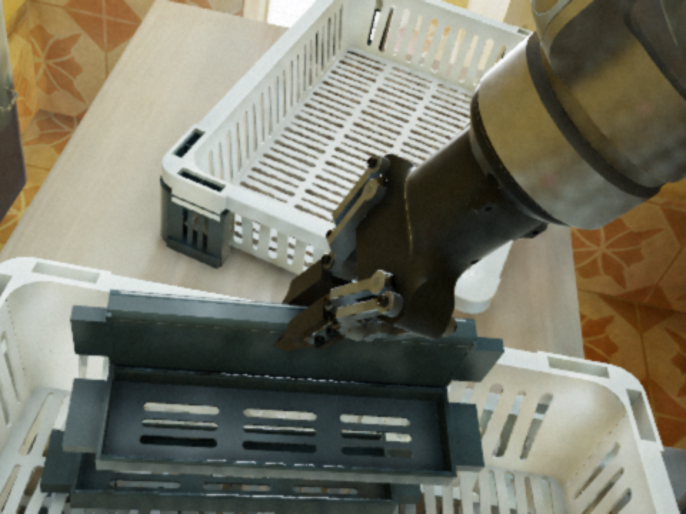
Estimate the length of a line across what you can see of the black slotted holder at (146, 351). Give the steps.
Real size ~ 9.5 cm
Opposite edges: (277, 478), (289, 305)
Size in pixels = sqrt((289 - 277)**2 + (478 - 305)**2) = 173 px
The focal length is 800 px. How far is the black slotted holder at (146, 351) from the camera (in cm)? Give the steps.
Depth = focal length * real size / size in pixels = 800 * 9.5 / 173 = 43.9 cm
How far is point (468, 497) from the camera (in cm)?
52.3
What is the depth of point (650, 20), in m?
0.277
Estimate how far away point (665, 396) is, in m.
1.644
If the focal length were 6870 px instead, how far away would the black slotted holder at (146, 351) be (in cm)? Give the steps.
Depth = focal length * real size / size in pixels = 6870 * 9.5 / 173 = 377.3 cm
